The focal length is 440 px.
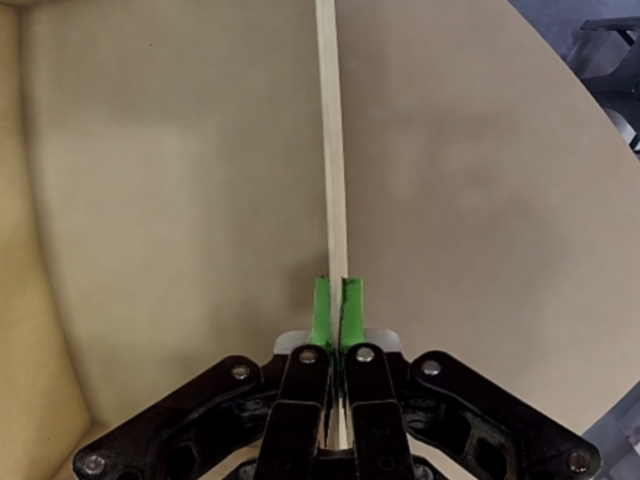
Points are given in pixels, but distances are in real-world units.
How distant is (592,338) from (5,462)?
0.422 m

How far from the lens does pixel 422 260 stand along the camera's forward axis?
279mm

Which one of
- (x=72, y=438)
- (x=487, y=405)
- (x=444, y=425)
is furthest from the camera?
(x=72, y=438)

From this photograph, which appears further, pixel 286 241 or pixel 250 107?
pixel 286 241

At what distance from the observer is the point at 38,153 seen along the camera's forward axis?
0.778 ft

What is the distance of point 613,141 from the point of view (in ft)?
0.817

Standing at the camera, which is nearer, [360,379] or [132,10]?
[360,379]

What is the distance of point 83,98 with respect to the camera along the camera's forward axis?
224mm

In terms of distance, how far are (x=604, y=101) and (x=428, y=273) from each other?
0.791 metres

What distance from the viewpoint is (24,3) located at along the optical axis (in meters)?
0.201

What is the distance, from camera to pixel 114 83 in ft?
0.723

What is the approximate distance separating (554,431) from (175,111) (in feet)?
0.735

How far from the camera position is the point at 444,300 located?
287 millimetres

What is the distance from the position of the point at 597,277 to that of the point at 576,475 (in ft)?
0.822

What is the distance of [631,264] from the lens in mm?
274

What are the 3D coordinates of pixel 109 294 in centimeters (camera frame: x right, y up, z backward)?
(-13.7, -3.8, -26.2)

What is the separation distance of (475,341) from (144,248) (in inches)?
9.11

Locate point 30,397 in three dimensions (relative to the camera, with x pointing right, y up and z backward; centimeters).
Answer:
(-19.0, -11.0, -23.4)

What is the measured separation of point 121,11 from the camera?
207 mm

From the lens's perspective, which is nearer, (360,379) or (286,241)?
(360,379)

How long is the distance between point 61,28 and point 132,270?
0.159 meters

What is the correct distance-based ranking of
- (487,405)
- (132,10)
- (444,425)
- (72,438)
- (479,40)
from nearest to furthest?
(487,405) → (444,425) → (132,10) → (479,40) → (72,438)

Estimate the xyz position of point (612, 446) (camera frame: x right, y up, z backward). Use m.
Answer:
(1.211, -0.884, -1.404)
